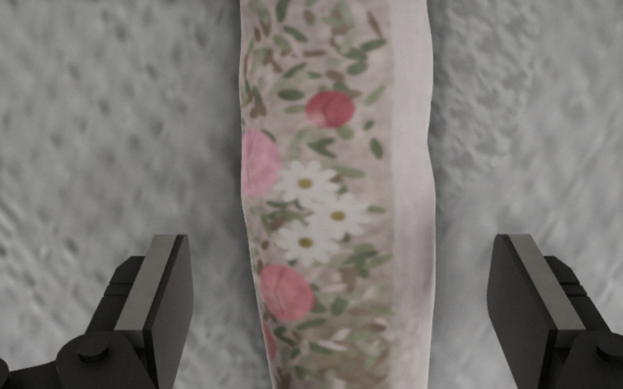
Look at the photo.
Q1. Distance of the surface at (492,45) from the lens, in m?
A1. roughly 0.165 m

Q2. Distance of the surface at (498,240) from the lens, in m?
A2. roughly 0.151 m

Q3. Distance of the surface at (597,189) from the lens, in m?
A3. roughly 0.174 m

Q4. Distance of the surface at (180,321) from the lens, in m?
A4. roughly 0.145 m

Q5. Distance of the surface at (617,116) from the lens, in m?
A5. roughly 0.169 m

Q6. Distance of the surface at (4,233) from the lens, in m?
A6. roughly 0.177 m

